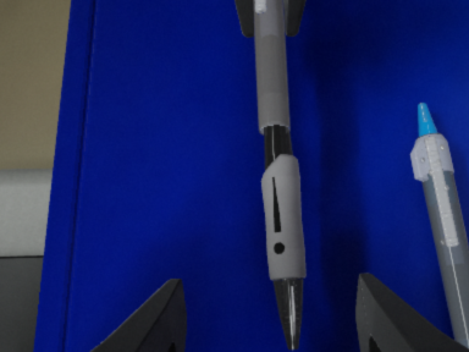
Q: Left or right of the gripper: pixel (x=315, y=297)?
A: right
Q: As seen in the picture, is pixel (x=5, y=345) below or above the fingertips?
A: below
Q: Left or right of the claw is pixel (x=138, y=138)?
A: left
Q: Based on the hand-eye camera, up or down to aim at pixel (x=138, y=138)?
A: up
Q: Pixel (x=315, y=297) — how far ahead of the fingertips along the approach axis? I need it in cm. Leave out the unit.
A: 2.9
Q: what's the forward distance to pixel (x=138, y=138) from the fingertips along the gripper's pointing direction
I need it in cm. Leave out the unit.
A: 6.9
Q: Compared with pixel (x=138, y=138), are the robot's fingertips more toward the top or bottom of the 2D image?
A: bottom
